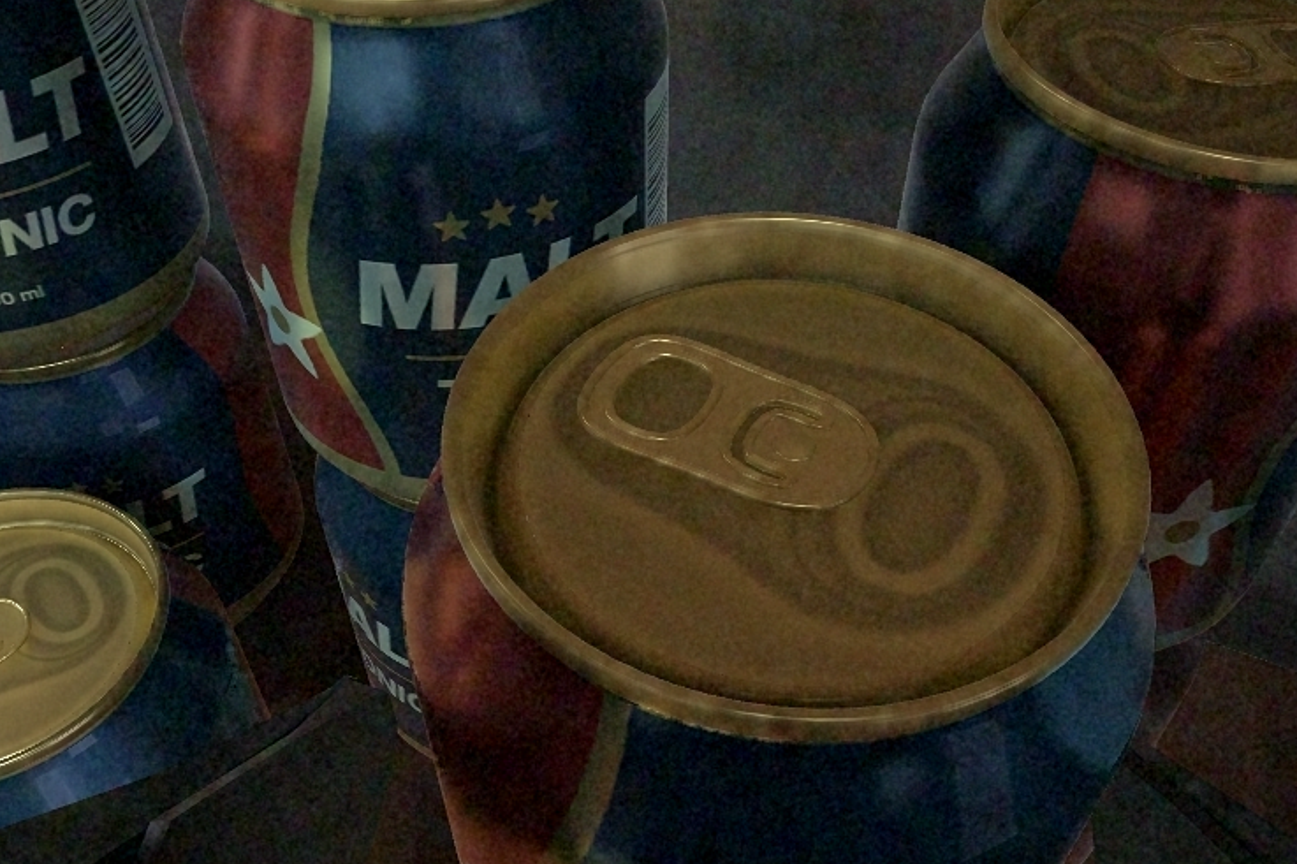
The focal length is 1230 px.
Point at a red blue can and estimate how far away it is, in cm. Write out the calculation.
Position in the image: (727, 509)
Endpoints: (417, 693), (1152, 667)
Apparent size = √((1152 - 417)² + (693 - 667)²) = 735 px
Physical size ≈ 5.6 cm
Distance = focal length · physical size / apparent size = 1230 · 5.6 / 735 = 9.4 cm
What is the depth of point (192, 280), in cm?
23.9
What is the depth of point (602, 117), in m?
0.155
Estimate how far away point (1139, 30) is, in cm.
14.7
